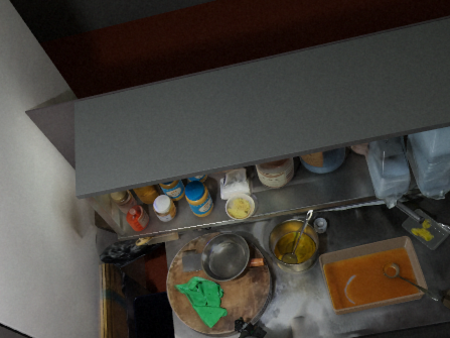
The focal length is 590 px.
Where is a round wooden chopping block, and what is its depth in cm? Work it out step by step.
Position in the image: (257, 287)
Edges: (174, 257), (260, 317)
Size in pixels = sqrt((260 - 174)^2 + (317 - 257)^2) = 105 px
Actual size ≈ 43.4 cm
Depth = focal length * actual size / size in pixels = 590 * 43.4 / 105 = 243.9 cm
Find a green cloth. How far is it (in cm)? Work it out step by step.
Position in the image: (211, 311)
Edges: (190, 278), (222, 316)
Size in pixels = sqrt((222 - 190)^2 + (316 - 278)^2) = 50 px
Actual size ≈ 20.7 cm
Depth = focal length * actual size / size in pixels = 590 * 20.7 / 50 = 244.3 cm
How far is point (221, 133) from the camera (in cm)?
194.4
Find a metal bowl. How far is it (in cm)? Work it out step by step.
Position in the image: (226, 248)
Edges: (206, 275), (243, 238)
Size in pixels = sqrt((243 - 206)^2 + (275 - 238)^2) = 52 px
Actual size ≈ 20.7 cm
Depth = focal length * actual size / size in pixels = 590 * 20.7 / 52 = 234.9 cm
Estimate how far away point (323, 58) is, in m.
1.975
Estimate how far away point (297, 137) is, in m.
1.876
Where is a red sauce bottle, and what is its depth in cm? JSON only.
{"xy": [134, 216], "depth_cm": 226.0}
